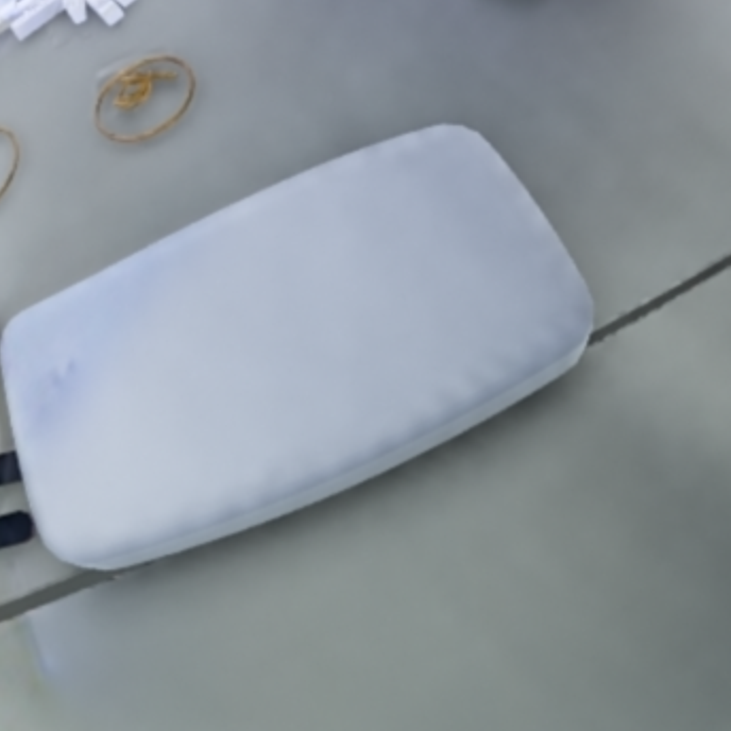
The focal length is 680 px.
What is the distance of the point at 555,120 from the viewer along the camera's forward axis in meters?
0.209

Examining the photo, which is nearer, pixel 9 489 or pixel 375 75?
pixel 9 489

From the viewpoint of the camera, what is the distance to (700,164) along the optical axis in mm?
195

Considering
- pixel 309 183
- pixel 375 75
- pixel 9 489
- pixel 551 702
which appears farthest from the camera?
pixel 375 75

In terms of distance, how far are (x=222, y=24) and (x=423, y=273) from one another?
15.9 cm

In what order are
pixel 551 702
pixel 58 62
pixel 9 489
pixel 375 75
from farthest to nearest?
pixel 58 62 > pixel 375 75 > pixel 9 489 > pixel 551 702

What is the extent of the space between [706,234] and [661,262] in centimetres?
1.8

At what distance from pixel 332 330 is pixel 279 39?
0.456ft

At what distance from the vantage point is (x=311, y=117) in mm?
227

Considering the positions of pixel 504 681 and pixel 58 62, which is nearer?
pixel 504 681

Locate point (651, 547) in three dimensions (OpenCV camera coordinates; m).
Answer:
(0.073, 0.051, 0.167)

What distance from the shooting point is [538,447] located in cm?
18.1

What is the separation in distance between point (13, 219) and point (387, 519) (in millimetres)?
181

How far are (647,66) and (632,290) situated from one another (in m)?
0.089

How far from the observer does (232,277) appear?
0.181 metres

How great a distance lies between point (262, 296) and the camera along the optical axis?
0.582 feet

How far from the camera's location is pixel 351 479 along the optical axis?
17.5 cm

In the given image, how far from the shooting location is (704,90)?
0.202 m

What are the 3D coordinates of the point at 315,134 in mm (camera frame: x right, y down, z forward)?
(-19, -78, 225)

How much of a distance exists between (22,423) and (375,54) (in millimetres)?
173

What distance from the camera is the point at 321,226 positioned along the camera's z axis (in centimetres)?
18.0

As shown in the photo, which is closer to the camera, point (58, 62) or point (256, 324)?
point (256, 324)

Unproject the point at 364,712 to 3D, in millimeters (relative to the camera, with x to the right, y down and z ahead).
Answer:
(-4, 93, 169)
